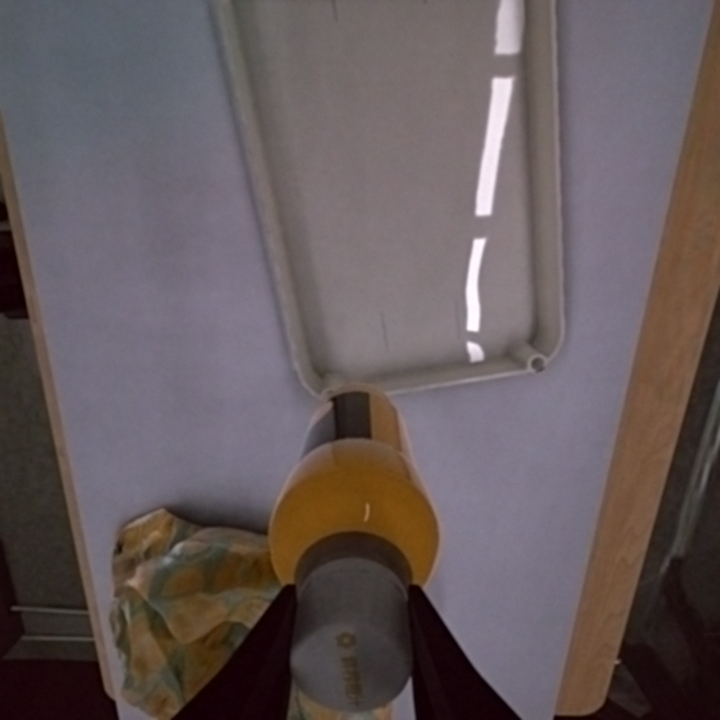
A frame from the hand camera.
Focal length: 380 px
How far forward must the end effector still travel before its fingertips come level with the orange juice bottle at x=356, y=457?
3.3cm
